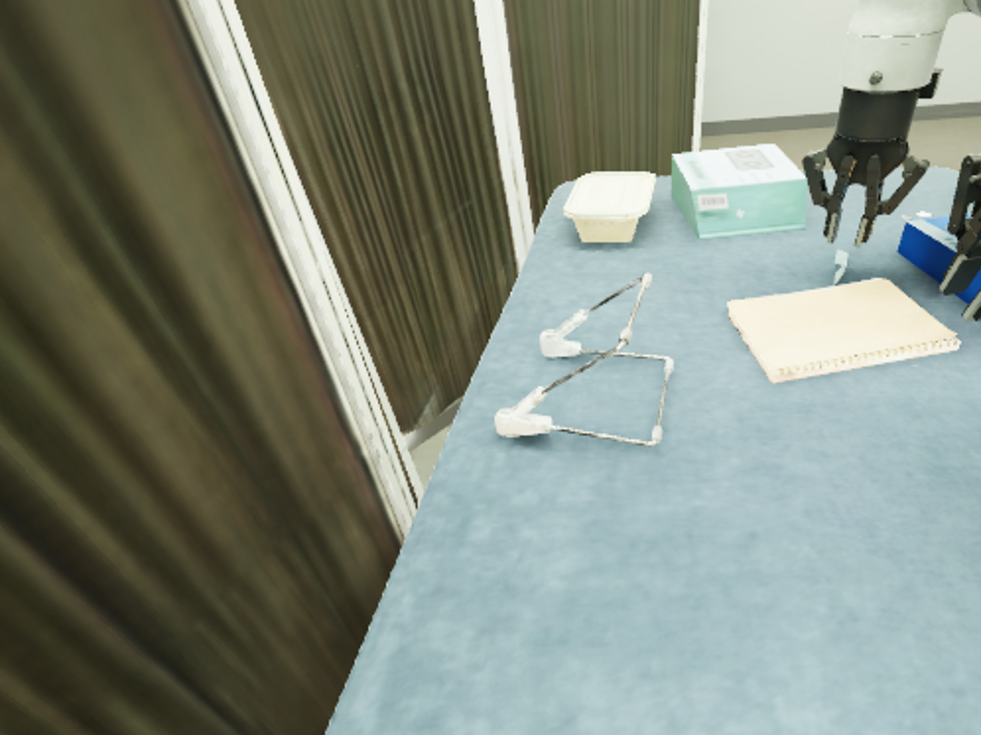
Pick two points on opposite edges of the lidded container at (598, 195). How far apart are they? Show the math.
Actual span ≈ 13.0 cm
Opposite edges: (569, 195), (651, 195)
Span in pixels = 651 − 569 = 82 px
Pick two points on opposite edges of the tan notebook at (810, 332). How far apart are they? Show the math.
Actual span ≈ 21.2 cm
Opposite edges: (746, 342), (929, 314)
Span in pixels = √((929 − 746)² + (342 − 314)²) = 185 px
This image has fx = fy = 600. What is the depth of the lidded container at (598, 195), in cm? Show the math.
Depth = focal length × actual span ÷ span in pixels = 600 × 13.0 ÷ 82 = 95.1 cm
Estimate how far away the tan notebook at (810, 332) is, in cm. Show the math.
Depth = focal length × actual span ÷ span in pixels = 600 × 21.2 ÷ 185 = 68.8 cm
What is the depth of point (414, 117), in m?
1.12
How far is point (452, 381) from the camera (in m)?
1.44
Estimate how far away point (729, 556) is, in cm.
46.5
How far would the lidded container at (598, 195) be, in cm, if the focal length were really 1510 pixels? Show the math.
Depth = focal length × actual span ÷ span in pixels = 1510 × 13.0 ÷ 82 = 239.4 cm
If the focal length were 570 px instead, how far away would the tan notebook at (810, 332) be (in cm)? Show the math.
Depth = focal length × actual span ÷ span in pixels = 570 × 21.2 ÷ 185 = 65.3 cm
